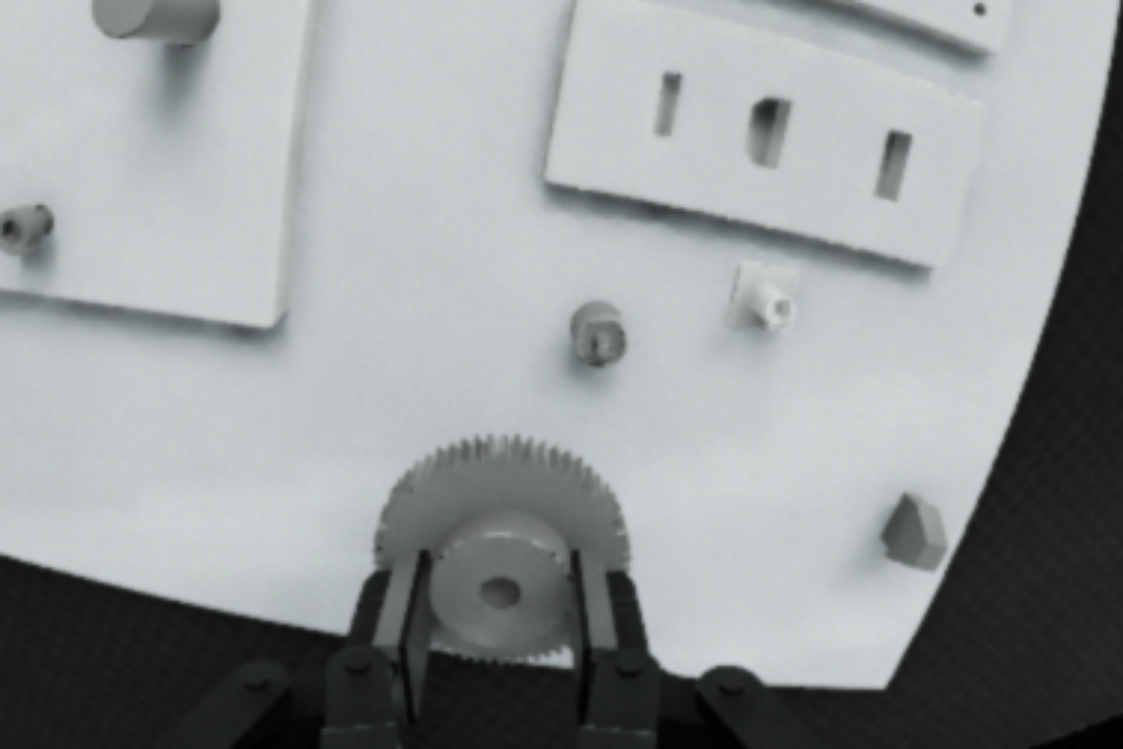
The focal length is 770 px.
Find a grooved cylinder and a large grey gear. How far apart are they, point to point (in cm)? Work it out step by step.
Grooved cylinder: at (598, 349), depth ≈ 18.9 cm
Large grey gear: at (488, 527), depth ≈ 16.8 cm
Difference across the image ≈ 4.9 cm
Depth difference = 18.9 - 16.8 = 2.1 cm
Straight-line distance = sqrt(difference across the image^2 + depth difference^2) = sqrt(4.9^2 + 2.1^2) = 5.3 cm
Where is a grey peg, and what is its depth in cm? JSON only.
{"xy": [153, 7], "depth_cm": 13.2}
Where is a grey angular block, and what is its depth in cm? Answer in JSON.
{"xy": [913, 515], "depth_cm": 21.9}
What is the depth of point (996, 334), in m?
0.209
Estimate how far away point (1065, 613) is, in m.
0.260
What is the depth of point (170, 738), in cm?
11.1
